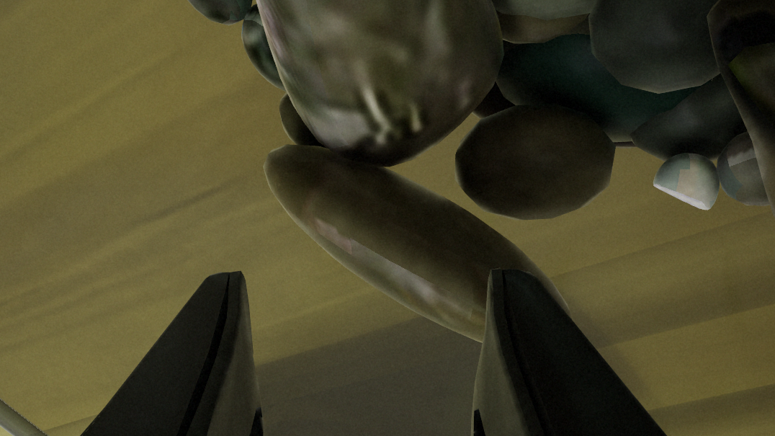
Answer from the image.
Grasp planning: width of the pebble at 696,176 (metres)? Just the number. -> 0.011
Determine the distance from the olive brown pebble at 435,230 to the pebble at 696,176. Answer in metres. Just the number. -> 0.056
